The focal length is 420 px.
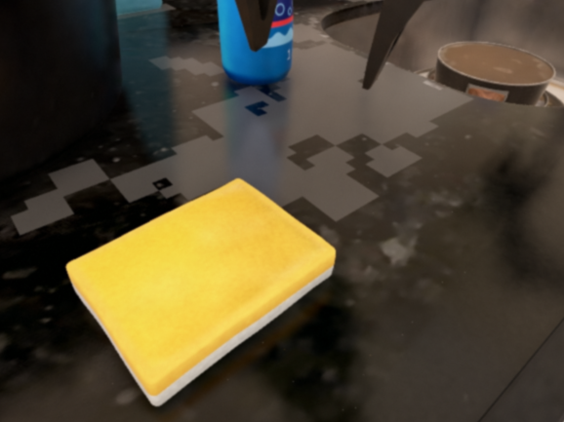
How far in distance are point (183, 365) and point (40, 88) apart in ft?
0.61

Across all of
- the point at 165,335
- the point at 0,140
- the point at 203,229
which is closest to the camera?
the point at 165,335

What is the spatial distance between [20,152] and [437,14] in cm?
71.6

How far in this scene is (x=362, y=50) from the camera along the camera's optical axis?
651 millimetres

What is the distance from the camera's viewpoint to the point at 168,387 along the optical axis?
16.1 cm

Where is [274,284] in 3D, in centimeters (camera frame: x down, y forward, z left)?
(3.3, 18.7, 0.3)

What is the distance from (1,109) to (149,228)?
0.363 ft

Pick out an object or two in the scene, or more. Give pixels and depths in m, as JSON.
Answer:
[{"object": "yellow sponge", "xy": [211, 265], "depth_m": 0.195}]

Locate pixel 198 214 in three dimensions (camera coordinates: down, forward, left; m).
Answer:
(0.002, 0.220, 0.044)

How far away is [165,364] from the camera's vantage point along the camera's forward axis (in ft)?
0.52

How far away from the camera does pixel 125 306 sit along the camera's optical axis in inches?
6.92

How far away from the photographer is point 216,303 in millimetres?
179

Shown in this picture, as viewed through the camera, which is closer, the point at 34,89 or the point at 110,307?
the point at 110,307

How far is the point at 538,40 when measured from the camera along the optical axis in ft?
2.70

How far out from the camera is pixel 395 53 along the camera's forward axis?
70.9 cm

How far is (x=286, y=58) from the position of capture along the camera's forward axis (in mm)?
378

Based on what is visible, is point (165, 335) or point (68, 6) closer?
point (165, 335)

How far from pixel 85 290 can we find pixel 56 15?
16.2cm
